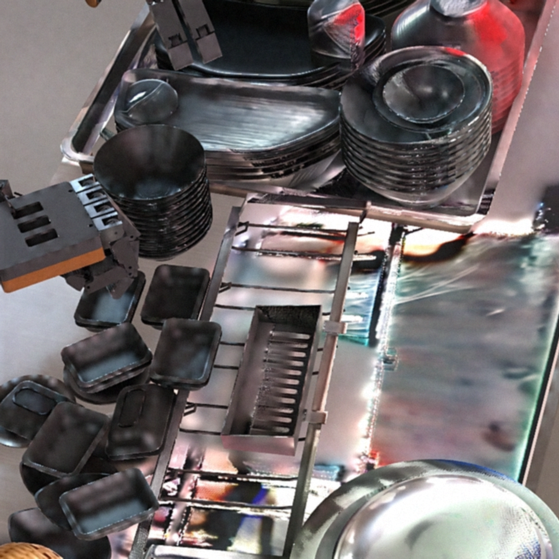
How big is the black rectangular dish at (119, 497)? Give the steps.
True size ≈ 9.2 cm
Opposite edges: (68, 520), (151, 488)
Size in the image = √((151 − 68)² + (520 − 488)²) = 89 px
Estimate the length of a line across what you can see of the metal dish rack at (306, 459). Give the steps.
True size ≈ 17.7 cm
Opposite edges: (153, 473), (305, 511)
Size in the image = √((305 − 153)² + (511 − 473)²) = 157 px
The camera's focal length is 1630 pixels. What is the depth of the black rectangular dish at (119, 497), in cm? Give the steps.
Distance = focal length × true size / size in the image = 1630 × 9.2 / 89 = 168.5 cm
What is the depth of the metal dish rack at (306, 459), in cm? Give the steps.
Distance = focal length × true size / size in the image = 1630 × 17.7 / 157 = 183.8 cm
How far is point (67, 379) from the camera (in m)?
1.905
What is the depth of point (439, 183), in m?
2.016
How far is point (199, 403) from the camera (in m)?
1.892
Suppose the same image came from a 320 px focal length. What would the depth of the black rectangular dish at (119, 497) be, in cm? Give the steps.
Distance = focal length × true size / size in the image = 320 × 9.2 / 89 = 33.1 cm
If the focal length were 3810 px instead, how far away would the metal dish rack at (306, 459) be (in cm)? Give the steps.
Distance = focal length × true size / size in the image = 3810 × 17.7 / 157 = 429.5 cm
